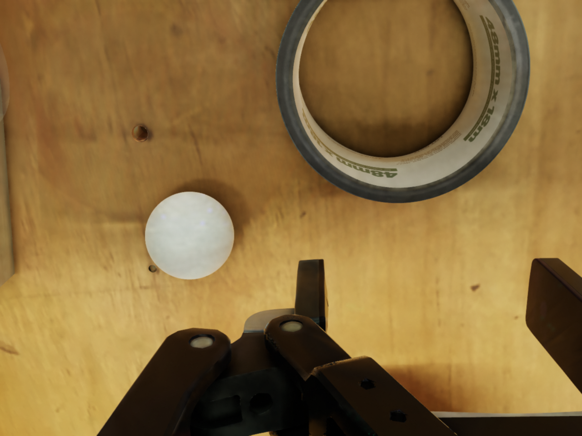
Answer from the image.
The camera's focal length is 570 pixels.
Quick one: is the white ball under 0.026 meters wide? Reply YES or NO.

NO

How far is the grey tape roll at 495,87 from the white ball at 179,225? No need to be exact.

0.14 meters

